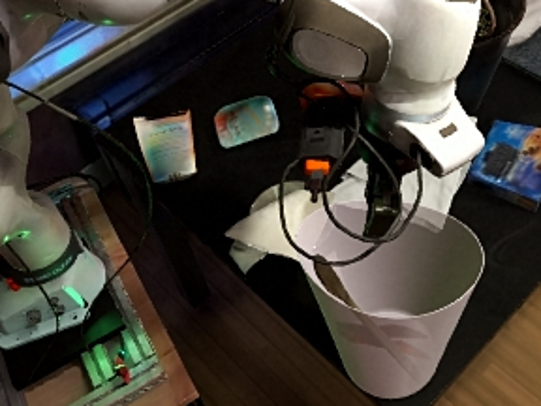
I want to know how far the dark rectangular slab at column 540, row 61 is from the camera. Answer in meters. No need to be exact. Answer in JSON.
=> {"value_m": 1.5}
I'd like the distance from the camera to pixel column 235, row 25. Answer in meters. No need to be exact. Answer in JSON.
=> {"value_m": 2.2}
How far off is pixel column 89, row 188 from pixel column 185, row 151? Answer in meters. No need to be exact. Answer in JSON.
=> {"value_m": 0.2}
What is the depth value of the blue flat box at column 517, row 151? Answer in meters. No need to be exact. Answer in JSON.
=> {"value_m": 1.3}
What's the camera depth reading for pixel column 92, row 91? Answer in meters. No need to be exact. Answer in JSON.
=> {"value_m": 2.2}
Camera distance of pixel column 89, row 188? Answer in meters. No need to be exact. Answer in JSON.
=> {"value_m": 1.5}
